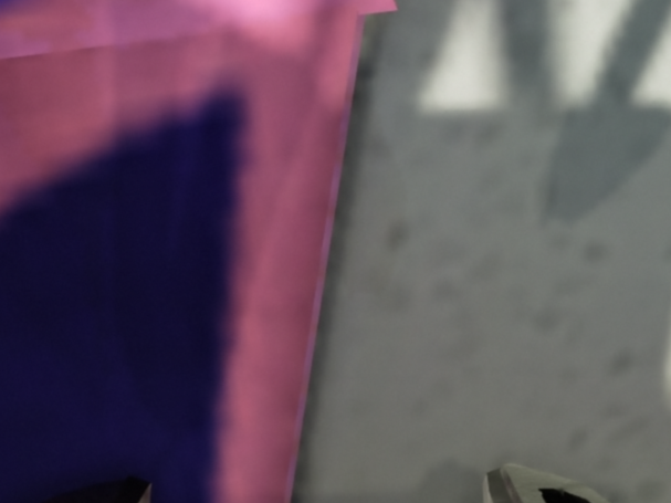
(1) the depth at the point at (176, 274) in metres? Answer in JSON.
Solution: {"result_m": 0.103}
(2) how far between the point at (97, 40) and the point at (355, 308)
(Unit: metres) Answer in JSON.
Solution: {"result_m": 0.045}
(3) For the point at (599, 302) and the point at (153, 238), whose distance to the camera is larger? Answer in JSON.
Solution: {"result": "point at (599, 302)"}
(4) Distance between the point at (176, 274) and the point at (599, 302) please
(Unit: metres) Answer in JSON.
Solution: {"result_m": 0.051}
(5) What is the distance between the camera and the point at (97, 40) in metres? Answer in JSON.
Solution: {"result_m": 0.091}
(6) Length of the straight line joining the point at (153, 238) and the point at (512, 498) in metres? Answer in JSON.
Solution: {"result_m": 0.038}
(7) Where along the depth axis is the point at (512, 498), counting from the camera in metres? Answer in JSON.
Solution: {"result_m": 0.094}
